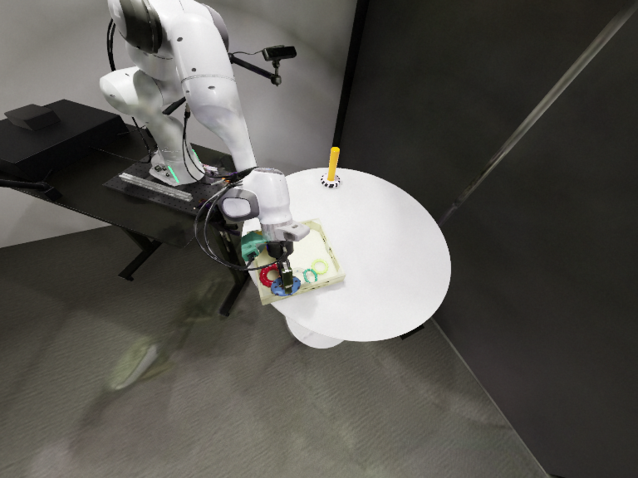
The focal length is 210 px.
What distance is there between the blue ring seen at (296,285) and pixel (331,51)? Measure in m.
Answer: 1.961m
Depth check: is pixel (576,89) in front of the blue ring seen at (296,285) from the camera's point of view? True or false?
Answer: false
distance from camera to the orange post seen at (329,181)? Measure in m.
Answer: 1.088m
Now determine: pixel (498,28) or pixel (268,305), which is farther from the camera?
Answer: pixel (268,305)
